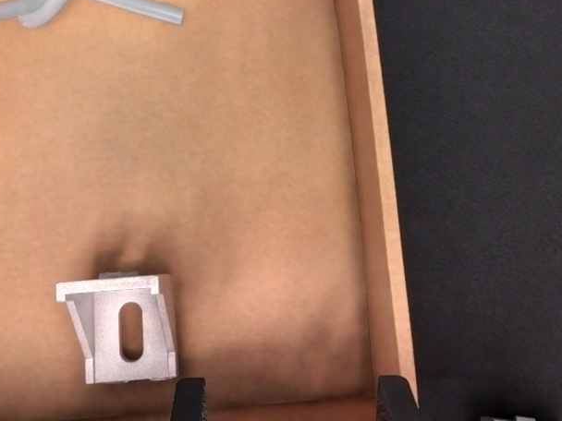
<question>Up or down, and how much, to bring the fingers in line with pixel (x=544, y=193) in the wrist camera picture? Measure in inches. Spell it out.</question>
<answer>Up: one inch.</answer>
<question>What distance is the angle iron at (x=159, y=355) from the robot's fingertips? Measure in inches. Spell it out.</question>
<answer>Three inches.</answer>
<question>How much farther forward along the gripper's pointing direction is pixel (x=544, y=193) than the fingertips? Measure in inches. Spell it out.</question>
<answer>Four inches.</answer>
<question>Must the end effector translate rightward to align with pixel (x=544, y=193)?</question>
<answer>Yes.</answer>
